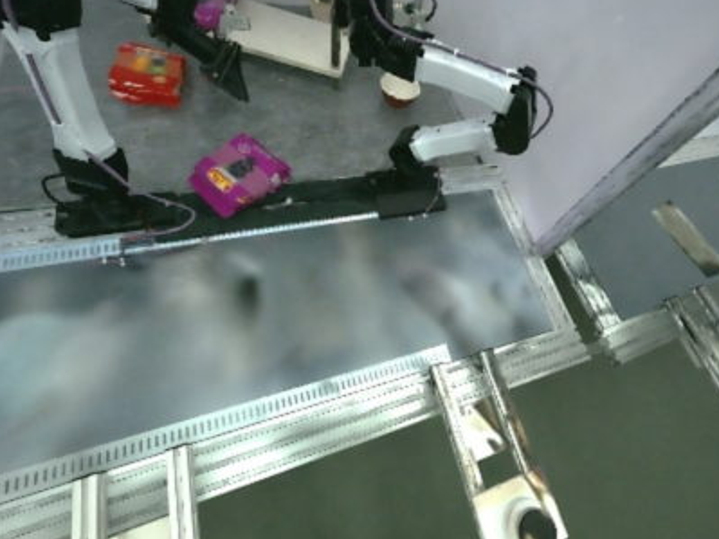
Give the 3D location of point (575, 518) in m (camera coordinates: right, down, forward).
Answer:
(0.863, 0.983, 1.284)

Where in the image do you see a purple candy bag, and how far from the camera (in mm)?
(218, 182), 838 mm

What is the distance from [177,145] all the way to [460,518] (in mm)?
1493

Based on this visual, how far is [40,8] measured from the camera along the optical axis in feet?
1.707

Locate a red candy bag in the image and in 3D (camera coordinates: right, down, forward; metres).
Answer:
(150, 71), at (-0.479, -0.478, 0.954)

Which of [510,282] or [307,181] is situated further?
[307,181]

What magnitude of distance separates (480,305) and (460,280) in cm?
7.6

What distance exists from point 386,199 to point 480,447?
59.5 cm

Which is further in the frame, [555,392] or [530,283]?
[555,392]

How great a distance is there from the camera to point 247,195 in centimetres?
83.7

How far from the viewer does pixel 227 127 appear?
96.9cm

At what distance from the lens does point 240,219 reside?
2.819ft

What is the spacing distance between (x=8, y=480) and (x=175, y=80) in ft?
2.734

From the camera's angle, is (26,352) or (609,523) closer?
(26,352)

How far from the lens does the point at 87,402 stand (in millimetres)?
695

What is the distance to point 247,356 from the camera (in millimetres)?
736

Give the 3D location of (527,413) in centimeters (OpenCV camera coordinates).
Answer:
(73.8, 62.3, 143.8)

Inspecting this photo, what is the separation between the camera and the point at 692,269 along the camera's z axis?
2.909 feet

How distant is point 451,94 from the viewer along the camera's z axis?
1154 mm
